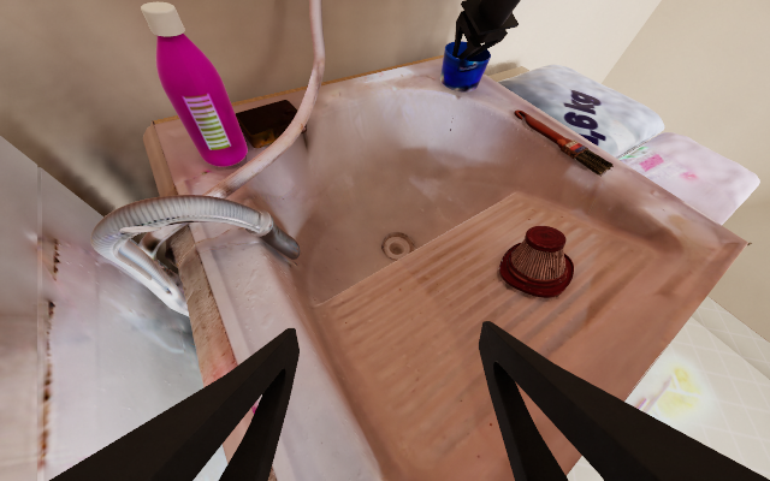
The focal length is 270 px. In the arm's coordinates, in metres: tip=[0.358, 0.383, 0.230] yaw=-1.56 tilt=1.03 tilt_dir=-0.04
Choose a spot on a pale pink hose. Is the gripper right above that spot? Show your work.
Pale pink hose: at (258, 165)
Where the gripper would land: (369, 388)
Offset right in the picture ~ -0.154 m
Offset up in the picture ~ 0.242 m
Picture right, in the arm's axes = (cos(yaw), sin(yaw)) = (cos(-1.56), sin(-1.56)) = (0.011, -1.000)
Picture up, in the arm's axes = (-sin(yaw), cos(yaw)) = (1.000, 0.011)
Move = offset right * picture right + offset up * picture up = -0.154 * (0.011, -1.000) + 0.242 * (1.000, 0.011) = (0.240, 0.157) m
Target = tip + move = (0.358, 0.383) + (0.240, 0.157) = (0.598, 0.540) m
Length of the move = sqrt(0.240**2 + 0.157**2) = 0.287 m
Lined up (within 0.02 m)? 0.287 >= 0.02, so no
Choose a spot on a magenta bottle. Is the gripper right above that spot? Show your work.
Magenta bottle: at (203, 104)
Where the gripper would land: (369, 388)
Offset right in the picture ~ -0.210 m
Offset up in the picture ~ 0.281 m
Picture right, in the arm's axes = (cos(yaw), sin(yaw)) = (cos(-1.56), sin(-1.56)) = (0.011, -1.000)
Picture up, in the arm's axes = (-sin(yaw), cos(yaw)) = (1.000, 0.011)
Move = offset right * picture right + offset up * picture up = -0.210 * (0.011, -1.000) + 0.281 * (1.000, 0.011) = (0.279, 0.213) m
Target = tip + move = (0.358, 0.383) + (0.279, 0.213) = (0.637, 0.596) m
Length of the move = sqrt(0.279**2 + 0.213**2) = 0.351 m
Lined up (within 0.02 m)? 0.351 >= 0.02, so no
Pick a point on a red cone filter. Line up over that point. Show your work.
Red cone filter: at (531, 257)
Where the gripper would land: (369, 388)
Offset right in the picture ~ 0.212 m
Offset up in the picture ~ 0.153 m
Picture right, in the arm's axes = (cos(yaw), sin(yaw)) = (cos(-1.56), sin(-1.56)) = (0.011, -1.000)
Picture up, in the arm's axes = (-sin(yaw), cos(yaw)) = (1.000, 0.011)
Move = offset right * picture right + offset up * picture up = 0.212 * (0.011, -1.000) + 0.153 * (1.000, 0.011) = (0.155, -0.210) m
Target = tip + move = (0.358, 0.383) + (0.155, -0.210) = (0.513, 0.173) m
Length of the move = sqrt(0.155**2 + (-0.210)**2) = 0.261 m
Already lined up (within 0.02 m)? 0.261 >= 0.02, so no
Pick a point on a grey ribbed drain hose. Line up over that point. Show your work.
Grey ribbed drain hose: at (116, 232)
Where the gripper would land: (369, 388)
Offset right in the picture ~ -0.223 m
Offset up in the picture ~ 0.102 m
Picture right, in the arm's axes = (cos(yaw), sin(yaw)) = (cos(-1.56), sin(-1.56)) = (0.011, -1.000)
Picture up, in the arm's axes = (-sin(yaw), cos(yaw)) = (1.000, 0.011)
Move = offset right * picture right + offset up * picture up = -0.223 * (0.011, -1.000) + 0.102 * (1.000, 0.011) = (0.100, 0.224) m
Target = tip + move = (0.358, 0.383) + (0.100, 0.224) = (0.458, 0.607) m
Length of the move = sqrt(0.100**2 + 0.224**2) = 0.245 m
Already lined up (within 0.02 m)? 0.245 >= 0.02, so no
